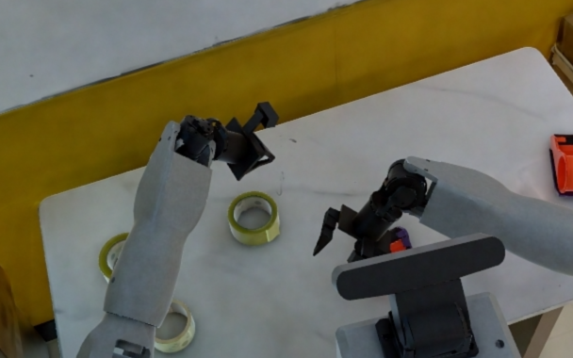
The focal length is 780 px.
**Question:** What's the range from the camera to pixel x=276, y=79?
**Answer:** About 178 centimetres.

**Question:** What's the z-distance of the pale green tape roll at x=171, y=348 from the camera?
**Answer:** About 147 centimetres.

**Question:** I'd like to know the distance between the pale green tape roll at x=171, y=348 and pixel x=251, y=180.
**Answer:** About 41 centimetres.

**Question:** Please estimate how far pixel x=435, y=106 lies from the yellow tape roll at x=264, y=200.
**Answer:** About 46 centimetres.

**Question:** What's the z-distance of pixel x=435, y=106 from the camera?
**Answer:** About 177 centimetres.

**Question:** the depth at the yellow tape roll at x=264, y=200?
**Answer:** About 162 centimetres.

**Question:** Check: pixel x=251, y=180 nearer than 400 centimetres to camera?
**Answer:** Yes.

